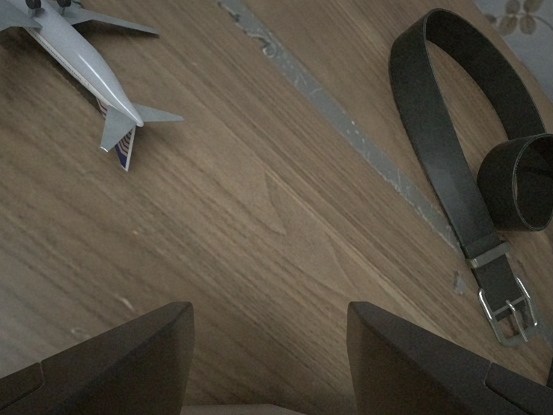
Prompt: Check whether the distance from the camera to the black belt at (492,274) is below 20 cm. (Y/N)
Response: N.

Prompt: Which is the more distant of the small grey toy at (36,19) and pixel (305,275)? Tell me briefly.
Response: Looks like pixel (305,275).

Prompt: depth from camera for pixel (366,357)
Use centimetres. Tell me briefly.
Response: Its depth is about 7.0 cm.

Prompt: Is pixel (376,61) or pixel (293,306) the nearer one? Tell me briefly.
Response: Pretty sure it's pixel (293,306).

